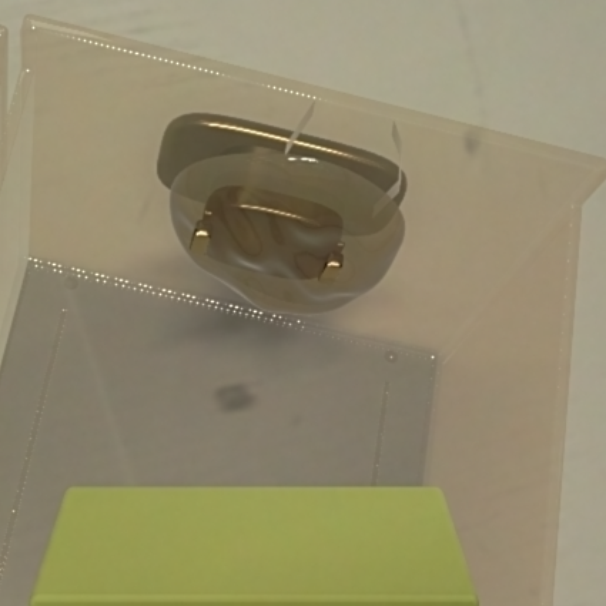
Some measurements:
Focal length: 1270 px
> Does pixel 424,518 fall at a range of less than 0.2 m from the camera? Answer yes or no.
Yes.
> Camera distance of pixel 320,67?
Roughly 25.8 cm.
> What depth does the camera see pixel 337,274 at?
Close to 19.8 cm.
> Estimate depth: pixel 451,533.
Somewhere near 9.8 cm.
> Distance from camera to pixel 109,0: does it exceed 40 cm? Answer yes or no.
No.
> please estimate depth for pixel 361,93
Approximately 25.8 cm.
